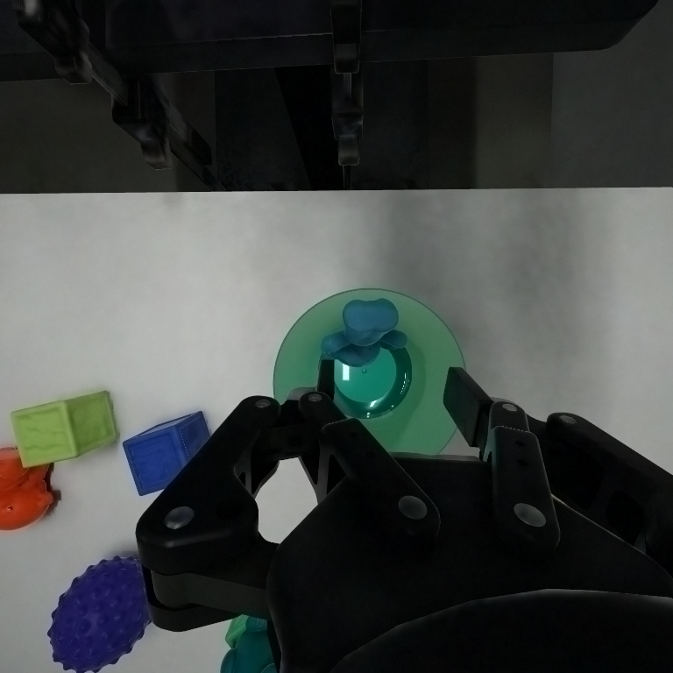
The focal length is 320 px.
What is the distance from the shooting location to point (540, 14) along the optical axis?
212 mm

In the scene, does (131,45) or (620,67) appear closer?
(131,45)

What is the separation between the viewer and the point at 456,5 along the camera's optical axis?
8.45 inches

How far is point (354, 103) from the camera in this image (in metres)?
0.255

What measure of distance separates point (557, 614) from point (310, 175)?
673 mm

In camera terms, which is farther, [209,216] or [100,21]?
[209,216]

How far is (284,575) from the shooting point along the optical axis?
0.199ft

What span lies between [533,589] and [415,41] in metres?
0.303

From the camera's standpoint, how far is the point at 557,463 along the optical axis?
4.48 inches

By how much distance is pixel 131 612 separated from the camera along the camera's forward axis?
0.293 metres

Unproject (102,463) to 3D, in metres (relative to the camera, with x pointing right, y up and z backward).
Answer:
(-0.257, -0.139, -0.352)

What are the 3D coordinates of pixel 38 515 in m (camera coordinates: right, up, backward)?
(-0.312, -0.187, -0.336)

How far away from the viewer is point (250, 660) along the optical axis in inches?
10.26

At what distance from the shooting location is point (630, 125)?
641 millimetres

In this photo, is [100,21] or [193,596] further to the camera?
[100,21]

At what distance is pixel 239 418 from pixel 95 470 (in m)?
0.362

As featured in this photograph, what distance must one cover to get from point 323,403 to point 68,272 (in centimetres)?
37.9
